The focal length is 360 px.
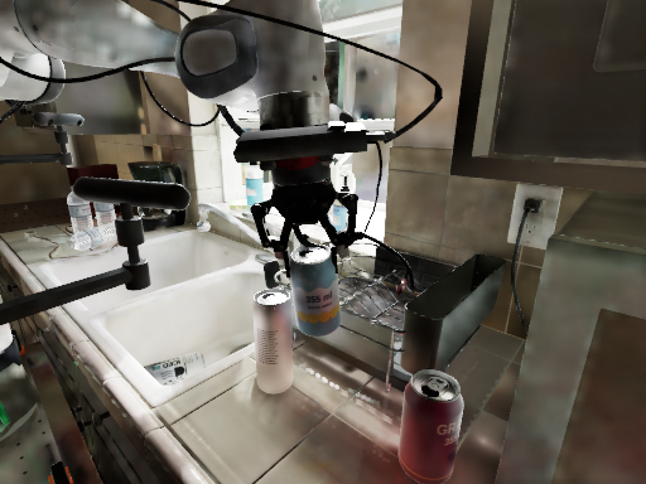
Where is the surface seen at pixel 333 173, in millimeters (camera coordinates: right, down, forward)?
(38, -241, 1244)

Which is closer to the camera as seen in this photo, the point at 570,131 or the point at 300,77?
the point at 570,131

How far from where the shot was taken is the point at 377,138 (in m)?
0.365

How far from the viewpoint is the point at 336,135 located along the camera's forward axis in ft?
1.150

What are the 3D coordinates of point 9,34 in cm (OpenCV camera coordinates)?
(-41.8, -27.6, 47.4)

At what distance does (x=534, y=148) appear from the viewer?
0.260 meters

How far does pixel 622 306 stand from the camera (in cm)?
27.5

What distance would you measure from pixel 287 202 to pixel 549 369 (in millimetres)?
328

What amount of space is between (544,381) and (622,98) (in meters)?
0.241

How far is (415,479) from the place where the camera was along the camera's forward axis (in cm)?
41.5

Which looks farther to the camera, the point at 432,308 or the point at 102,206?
the point at 102,206

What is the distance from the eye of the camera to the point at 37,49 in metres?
0.483

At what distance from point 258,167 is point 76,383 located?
2.644 ft

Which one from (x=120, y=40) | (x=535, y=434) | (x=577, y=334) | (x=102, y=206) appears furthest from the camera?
(x=102, y=206)

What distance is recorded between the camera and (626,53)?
0.214m

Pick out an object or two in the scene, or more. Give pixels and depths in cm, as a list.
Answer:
- blue drink can [324,291]: 46.8 cm
- red can [438,416]: 38.1 cm
- dish rack cutlery holder [427,343]: 48.9 cm
- clear plastic water bottle [81,241]: 114.5 cm

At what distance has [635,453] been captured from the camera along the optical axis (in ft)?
0.956

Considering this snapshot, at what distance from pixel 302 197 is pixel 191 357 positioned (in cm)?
61.7
